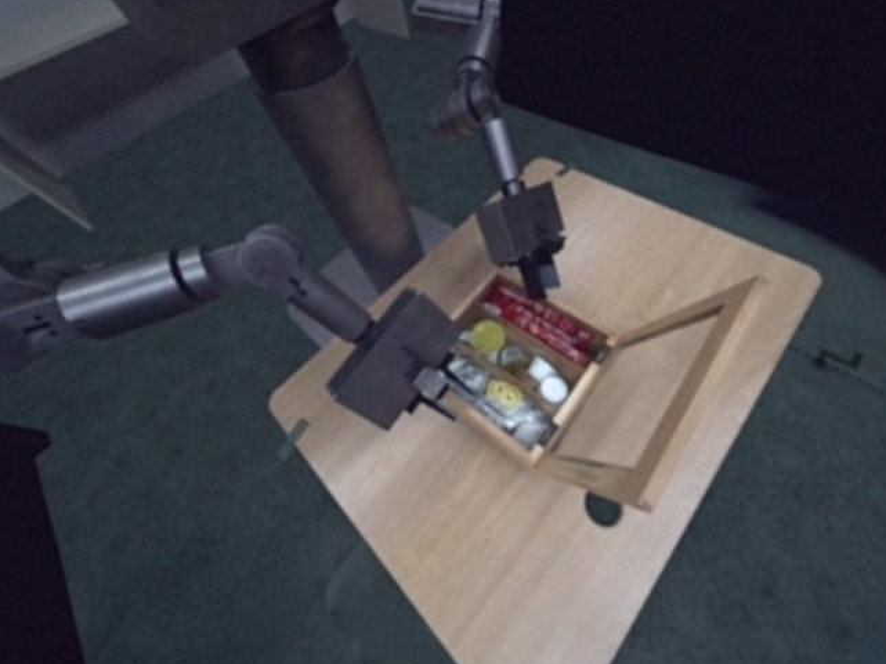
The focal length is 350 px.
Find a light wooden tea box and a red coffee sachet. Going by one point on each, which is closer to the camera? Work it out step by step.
Light wooden tea box: pixel (666, 370), depth: about 34.3 cm
Red coffee sachet: pixel (528, 323), depth: about 55.0 cm
Comparison: 34.3 < 55.0
Answer: light wooden tea box
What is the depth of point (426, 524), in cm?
49.1
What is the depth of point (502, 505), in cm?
49.1
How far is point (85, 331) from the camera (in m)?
0.317
